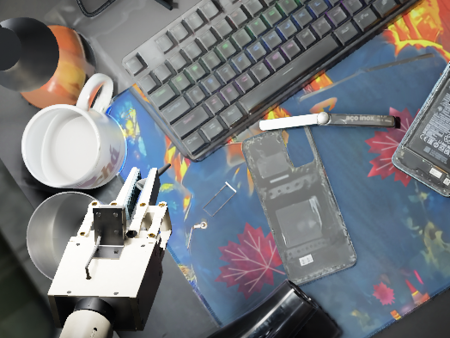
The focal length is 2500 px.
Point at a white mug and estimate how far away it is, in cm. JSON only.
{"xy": [66, 146], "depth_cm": 260.2}
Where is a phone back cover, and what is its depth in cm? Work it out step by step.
Location: (307, 192)
Endpoints: (264, 214), (332, 190)
Size in pixels = sqrt((332 - 264)^2 + (214 - 190)^2) = 72 px
Real size: about 7.4 cm
Distance = focal length * real size / size in pixels = 2500 * 7.4 / 72 = 256.9 cm
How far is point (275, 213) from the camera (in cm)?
255.2
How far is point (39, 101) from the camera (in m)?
2.60
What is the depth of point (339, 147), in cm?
253.8
